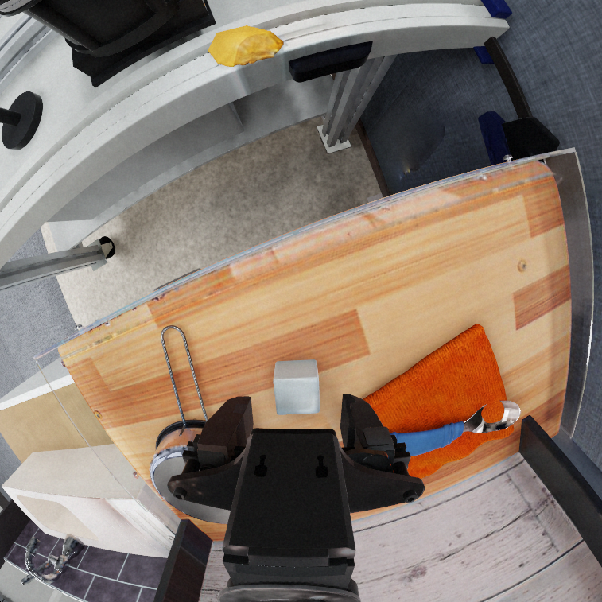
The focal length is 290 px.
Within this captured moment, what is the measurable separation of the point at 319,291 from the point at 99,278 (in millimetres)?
787

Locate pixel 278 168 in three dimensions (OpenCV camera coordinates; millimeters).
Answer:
(-52, -308, 632)

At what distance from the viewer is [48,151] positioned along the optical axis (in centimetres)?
13.6

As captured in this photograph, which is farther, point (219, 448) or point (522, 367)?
point (522, 367)

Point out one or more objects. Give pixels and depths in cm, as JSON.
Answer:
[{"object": "spoon", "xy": [413, 446], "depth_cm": 17.0}, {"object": "light grey cube", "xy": [293, 400], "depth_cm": 15.5}]

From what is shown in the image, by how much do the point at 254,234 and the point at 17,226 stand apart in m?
0.541

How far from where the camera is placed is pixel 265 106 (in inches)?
16.81

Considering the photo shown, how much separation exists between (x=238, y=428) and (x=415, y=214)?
0.475 ft

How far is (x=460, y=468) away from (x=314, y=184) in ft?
2.019

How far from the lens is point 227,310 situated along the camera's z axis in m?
0.167

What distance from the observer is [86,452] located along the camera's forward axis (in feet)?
0.943

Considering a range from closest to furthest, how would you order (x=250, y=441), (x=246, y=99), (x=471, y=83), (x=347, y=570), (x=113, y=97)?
1. (x=347, y=570)
2. (x=250, y=441)
3. (x=113, y=97)
4. (x=471, y=83)
5. (x=246, y=99)

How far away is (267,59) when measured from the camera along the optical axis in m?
0.128

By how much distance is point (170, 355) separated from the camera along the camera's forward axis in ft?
0.572

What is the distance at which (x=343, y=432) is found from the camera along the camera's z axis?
143 mm

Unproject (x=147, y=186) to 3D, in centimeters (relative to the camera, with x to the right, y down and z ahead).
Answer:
(-28.1, -21.0, 45.9)

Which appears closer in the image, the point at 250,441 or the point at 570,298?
the point at 250,441

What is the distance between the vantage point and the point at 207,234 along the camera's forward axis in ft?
2.199
